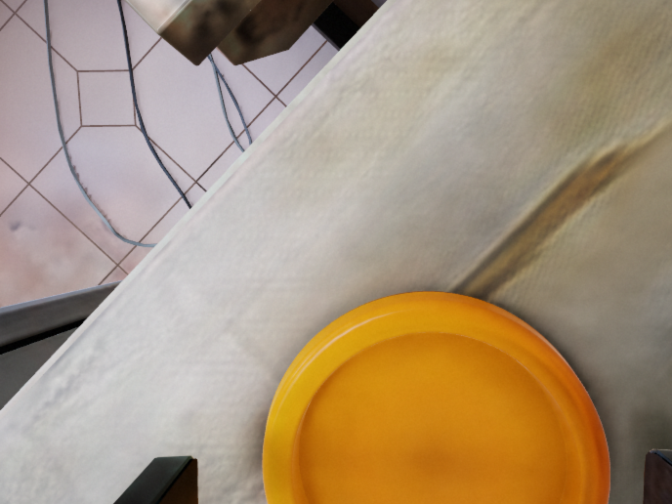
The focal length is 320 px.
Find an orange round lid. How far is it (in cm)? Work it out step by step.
Position in the image: (390, 478)
Edge pixels: (262, 450), (608, 450)
Size in the image = 608 - 262 = 346 px
True size ≈ 7.6 cm
Depth = focal length · true size / size in the image = 320 · 7.6 / 346 = 7.0 cm
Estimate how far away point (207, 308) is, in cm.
7.8
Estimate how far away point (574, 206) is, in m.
0.076
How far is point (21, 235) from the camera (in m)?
0.981
